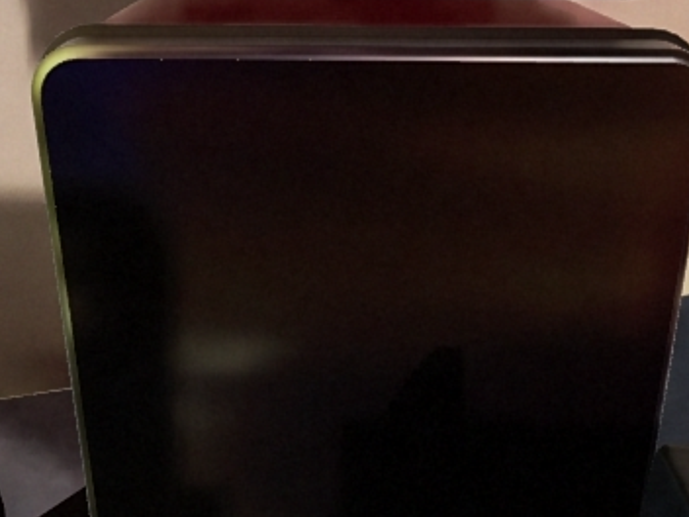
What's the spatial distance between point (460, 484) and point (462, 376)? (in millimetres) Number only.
20
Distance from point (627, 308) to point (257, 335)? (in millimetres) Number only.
55
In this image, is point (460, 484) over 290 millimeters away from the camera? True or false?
false
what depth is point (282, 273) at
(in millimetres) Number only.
135
